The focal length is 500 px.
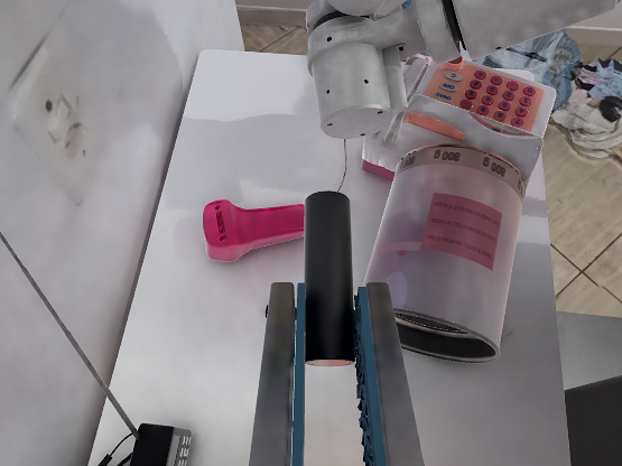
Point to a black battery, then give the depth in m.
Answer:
(336, 303), 0.134 m

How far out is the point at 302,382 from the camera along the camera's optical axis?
0.354 ft

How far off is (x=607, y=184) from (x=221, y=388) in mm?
1581

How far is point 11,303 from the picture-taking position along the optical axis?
34.6 cm

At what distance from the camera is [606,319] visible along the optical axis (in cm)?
115.3

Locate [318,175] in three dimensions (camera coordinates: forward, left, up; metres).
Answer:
(0.583, -0.009, 0.068)

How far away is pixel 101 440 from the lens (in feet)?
1.553

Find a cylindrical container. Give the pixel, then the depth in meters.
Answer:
(437,294), 0.391 meters

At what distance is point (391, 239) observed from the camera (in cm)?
43.6

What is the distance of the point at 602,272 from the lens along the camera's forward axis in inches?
58.99

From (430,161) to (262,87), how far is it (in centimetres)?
28.2

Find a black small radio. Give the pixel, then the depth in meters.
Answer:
(169, 444), 0.409 meters

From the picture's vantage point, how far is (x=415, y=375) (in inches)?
19.23

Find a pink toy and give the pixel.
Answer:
(237, 227)

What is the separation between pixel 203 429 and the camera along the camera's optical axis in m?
0.475

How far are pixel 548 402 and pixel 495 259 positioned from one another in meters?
0.169

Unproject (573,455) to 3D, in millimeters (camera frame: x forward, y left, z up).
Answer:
(799, -420, -356)

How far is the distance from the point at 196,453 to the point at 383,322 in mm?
411

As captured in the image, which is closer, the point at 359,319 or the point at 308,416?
the point at 359,319

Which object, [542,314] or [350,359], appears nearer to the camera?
[350,359]

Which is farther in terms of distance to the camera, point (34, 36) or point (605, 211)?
point (605, 211)
